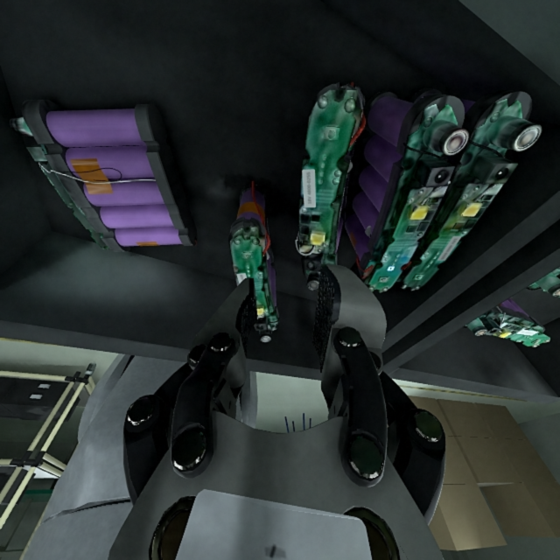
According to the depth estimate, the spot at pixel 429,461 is 6.2 cm from the camera.
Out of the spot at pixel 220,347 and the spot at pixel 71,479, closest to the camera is the spot at pixel 220,347.
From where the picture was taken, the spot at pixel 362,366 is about 6.8 cm away.
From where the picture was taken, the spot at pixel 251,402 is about 36.7 cm away.
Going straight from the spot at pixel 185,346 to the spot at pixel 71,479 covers 18.1 cm.
